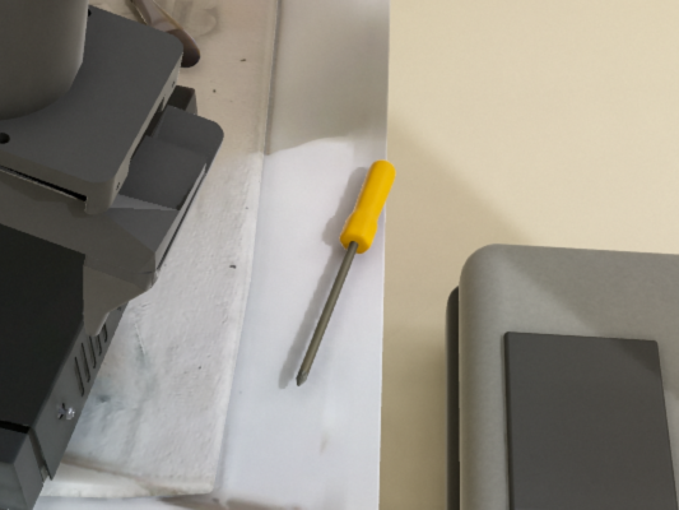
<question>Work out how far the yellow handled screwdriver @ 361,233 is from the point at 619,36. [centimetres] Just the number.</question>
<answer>133.6</answer>
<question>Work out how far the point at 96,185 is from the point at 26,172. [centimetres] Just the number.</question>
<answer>1.9</answer>
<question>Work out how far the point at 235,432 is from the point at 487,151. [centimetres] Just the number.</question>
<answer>119.1</answer>
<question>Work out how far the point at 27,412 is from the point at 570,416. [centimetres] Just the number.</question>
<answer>79.2</answer>
